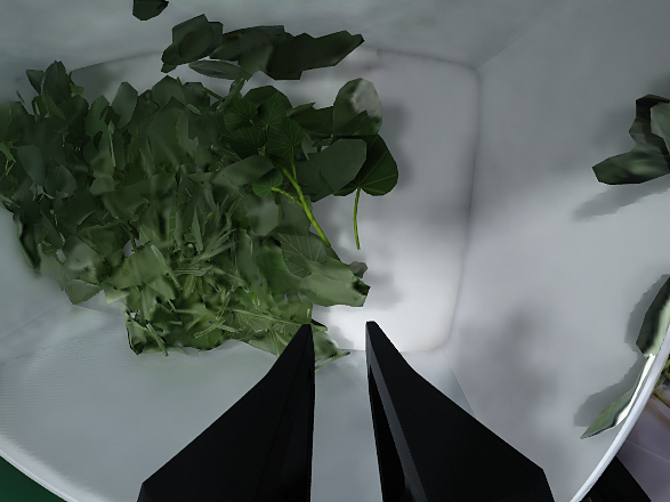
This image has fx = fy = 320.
**Question:** The green leaf at (x=378, y=172) nearer to the lens than pixel (x=524, y=380)?
**Answer:** no

**Question:** Pixel (x=39, y=339) nearer to the lens than pixel (x=554, y=21)?
**Answer:** no

**Question:** The green sprig at (x=269, y=111) nearer to the lens than pixel (x=444, y=348)?
**Answer:** yes

**Question:** Pixel (x=113, y=437) nearer to the lens than pixel (x=211, y=56)?
**Answer:** yes

**Question:** Which of the leaves at (x=179, y=179) or pixel (x=124, y=247) is the shorter distance from the camera? Answer in a sentence.
**Answer:** Of the leaves at (x=179, y=179) and pixel (x=124, y=247), nearest the camera position is the leaves at (x=179, y=179).

